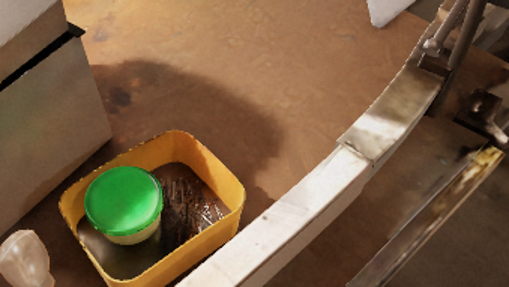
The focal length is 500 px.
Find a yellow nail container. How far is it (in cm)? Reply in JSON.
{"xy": [144, 262], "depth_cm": 60.2}
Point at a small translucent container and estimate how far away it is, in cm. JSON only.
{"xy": [27, 253], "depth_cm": 57.8}
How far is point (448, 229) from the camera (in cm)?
139.6
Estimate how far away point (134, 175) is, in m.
0.612
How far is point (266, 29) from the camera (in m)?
0.856
